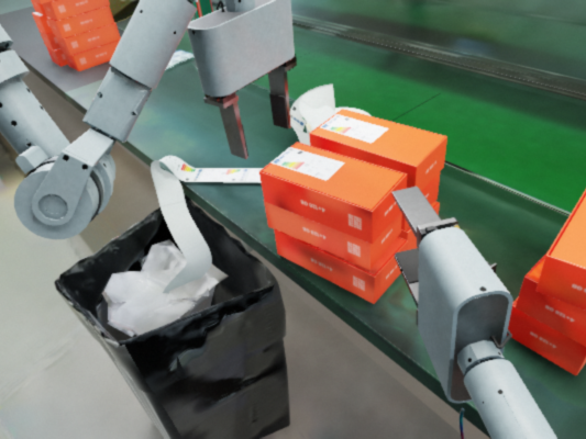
the orange box at <357, 189> depth value = 59.7 cm
the white energy label at <321, 166> observed depth = 64.5 cm
est. distance the white label strip at <162, 179> to the spot at pixel <271, 384> = 54.8 cm
farther item, the white label strip at <162, 179> vs the spot at pixel <383, 134> = the white label strip at <162, 179>
closest between the spot at pixel <474, 304> and the spot at pixel <102, 316> = the spot at pixel <474, 304>
